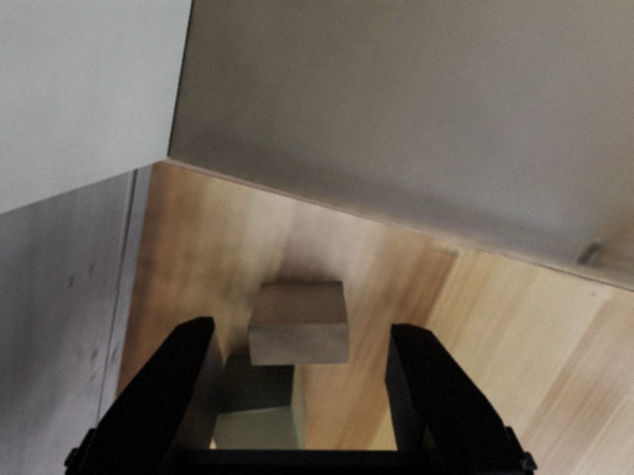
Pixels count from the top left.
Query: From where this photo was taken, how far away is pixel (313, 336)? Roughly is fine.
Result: 4 inches
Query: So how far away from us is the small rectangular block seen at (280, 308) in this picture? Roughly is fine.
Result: 5 inches
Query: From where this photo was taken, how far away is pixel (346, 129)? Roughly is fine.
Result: 5 inches
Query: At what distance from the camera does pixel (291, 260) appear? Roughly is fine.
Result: 5 inches
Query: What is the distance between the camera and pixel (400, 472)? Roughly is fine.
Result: 3 inches
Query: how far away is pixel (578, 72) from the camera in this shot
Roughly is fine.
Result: 5 inches
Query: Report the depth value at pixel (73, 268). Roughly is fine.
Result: 4 inches
